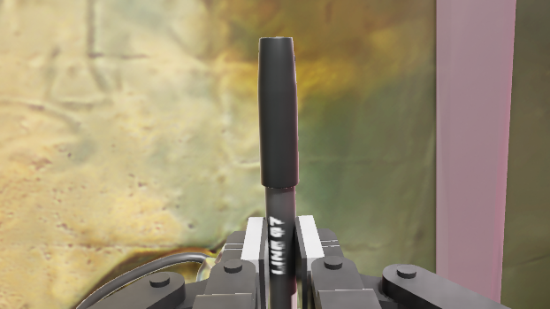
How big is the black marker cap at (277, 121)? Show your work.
Physical size ≈ 4.7 cm
Edges: (275, 37), (280, 188)
Apparent size = √((280 − 275)² + (188 − 37)²) = 151 px
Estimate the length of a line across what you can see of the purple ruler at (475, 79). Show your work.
Physical size ≈ 3.5 cm
Edges: (435, 79), (511, 79)
Apparent size = 511 − 435 = 76 px
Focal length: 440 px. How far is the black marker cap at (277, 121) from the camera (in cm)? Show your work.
Distance from the camera = focal length × physical size ÷ apparent size = 440 × 4.7 ÷ 151 = 13.7 cm
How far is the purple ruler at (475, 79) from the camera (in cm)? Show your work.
Distance from the camera = focal length × physical size ÷ apparent size = 440 × 3.5 ÷ 76 = 20.3 cm
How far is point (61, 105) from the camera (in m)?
0.200
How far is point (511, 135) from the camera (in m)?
0.212
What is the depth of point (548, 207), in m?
0.225
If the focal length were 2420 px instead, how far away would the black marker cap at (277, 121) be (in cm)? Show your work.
Distance from the camera = focal length × physical size ÷ apparent size = 2420 × 4.7 ÷ 151 = 75.3 cm
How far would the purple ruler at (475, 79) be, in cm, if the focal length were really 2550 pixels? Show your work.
Distance from the camera = focal length × physical size ÷ apparent size = 2550 × 3.5 ÷ 76 = 117.4 cm
